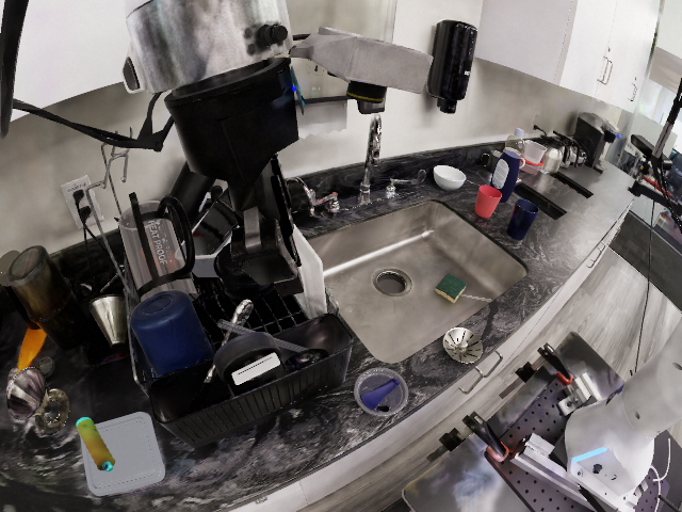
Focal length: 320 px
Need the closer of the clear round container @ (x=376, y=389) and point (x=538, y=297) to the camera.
The clear round container @ (x=376, y=389) is nearer the lens.
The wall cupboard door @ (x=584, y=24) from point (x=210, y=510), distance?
It comes to 1411 millimeters.
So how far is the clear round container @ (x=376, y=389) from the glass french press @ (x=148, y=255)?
approx 423 millimeters
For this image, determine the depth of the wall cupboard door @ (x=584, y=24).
It's roughly 566 millimeters from the lens.
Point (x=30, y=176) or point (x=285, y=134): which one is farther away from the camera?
Point (x=30, y=176), I'd say.
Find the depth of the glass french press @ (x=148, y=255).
The depth is 429 millimeters.
